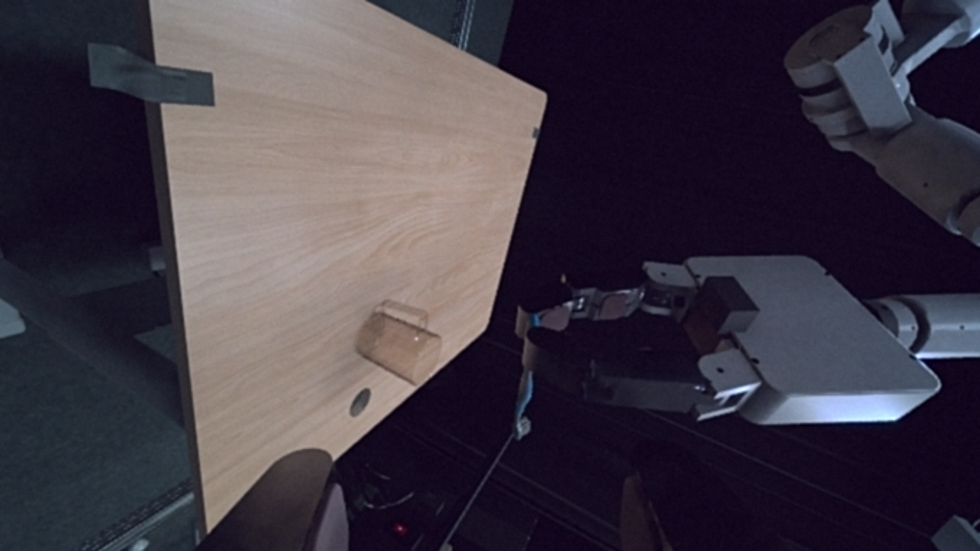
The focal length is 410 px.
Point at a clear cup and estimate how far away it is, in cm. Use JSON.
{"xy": [418, 353], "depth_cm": 52.5}
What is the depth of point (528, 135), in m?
0.873
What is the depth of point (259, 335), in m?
0.406
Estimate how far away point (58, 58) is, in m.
0.657
